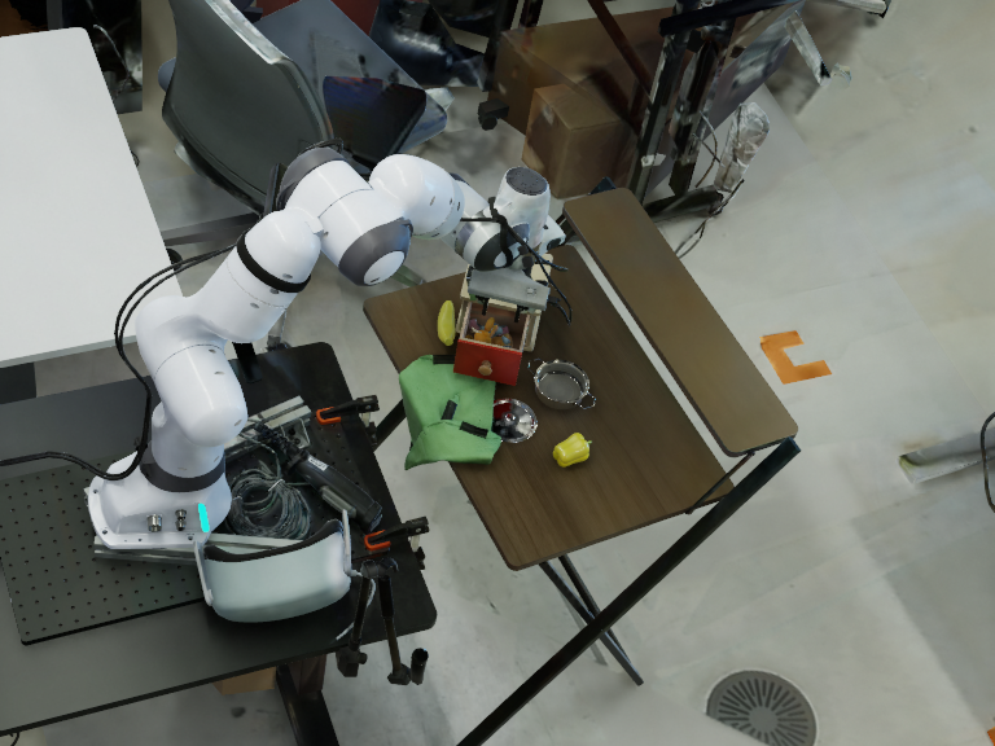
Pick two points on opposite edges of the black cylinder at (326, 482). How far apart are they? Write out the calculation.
Physical span ≈ 26.6 cm
Opposite edges: (254, 426), (378, 523)
Span in pixels = √((378 − 254)² + (523 − 426)²) = 157 px
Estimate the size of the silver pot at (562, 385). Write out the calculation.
Physical span ≈ 9.9 cm
Opposite edges: (535, 384), (589, 384)
Span in pixels = 589 − 535 = 54 px
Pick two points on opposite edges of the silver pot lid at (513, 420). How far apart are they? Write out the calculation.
Physical span ≈ 7.9 cm
Opposite edges: (492, 420), (536, 420)
Span in pixels = 536 − 492 = 44 px
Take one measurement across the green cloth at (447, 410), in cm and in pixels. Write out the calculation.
Physical span ≈ 16.1 cm
Opposite edges: (405, 413), (493, 407)
Span in pixels = √((493 − 405)² + (413 − 407)²) = 88 px
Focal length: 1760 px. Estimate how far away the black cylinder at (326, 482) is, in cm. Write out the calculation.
Depth = focal length × physical span ÷ span in pixels = 1760 × 26.6 ÷ 157 = 298.2 cm
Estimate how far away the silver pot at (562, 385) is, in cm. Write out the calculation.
Depth = focal length × physical span ÷ span in pixels = 1760 × 9.9 ÷ 54 = 322.7 cm
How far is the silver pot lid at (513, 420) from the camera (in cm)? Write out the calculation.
Depth = focal length × physical span ÷ span in pixels = 1760 × 7.9 ÷ 44 = 316.0 cm
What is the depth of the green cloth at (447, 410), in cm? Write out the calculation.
Depth = focal length × physical span ÷ span in pixels = 1760 × 16.1 ÷ 88 = 322.0 cm
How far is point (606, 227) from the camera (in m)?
3.286
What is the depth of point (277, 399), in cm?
305.1
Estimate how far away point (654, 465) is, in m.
3.107
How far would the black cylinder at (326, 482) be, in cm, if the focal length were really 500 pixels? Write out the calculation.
Depth = focal length × physical span ÷ span in pixels = 500 × 26.6 ÷ 157 = 84.7 cm
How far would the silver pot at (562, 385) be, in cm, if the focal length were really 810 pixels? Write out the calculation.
Depth = focal length × physical span ÷ span in pixels = 810 × 9.9 ÷ 54 = 148.5 cm
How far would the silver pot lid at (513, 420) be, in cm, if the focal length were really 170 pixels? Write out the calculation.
Depth = focal length × physical span ÷ span in pixels = 170 × 7.9 ÷ 44 = 30.5 cm
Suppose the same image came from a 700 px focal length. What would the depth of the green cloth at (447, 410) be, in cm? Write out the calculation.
Depth = focal length × physical span ÷ span in pixels = 700 × 16.1 ÷ 88 = 128.1 cm
